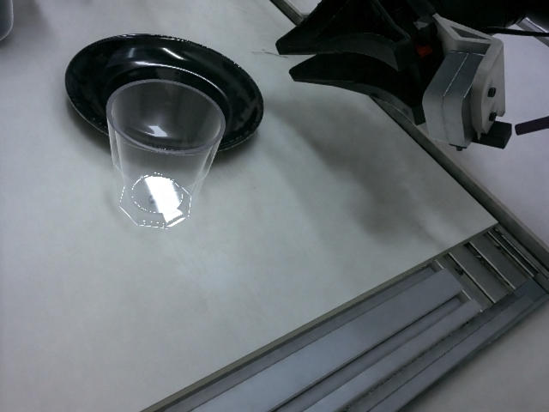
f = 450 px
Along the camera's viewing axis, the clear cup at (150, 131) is 28.6 centimeters out.
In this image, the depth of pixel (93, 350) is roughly 22.7 centimeters.
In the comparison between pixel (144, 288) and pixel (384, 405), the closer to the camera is pixel (144, 288).
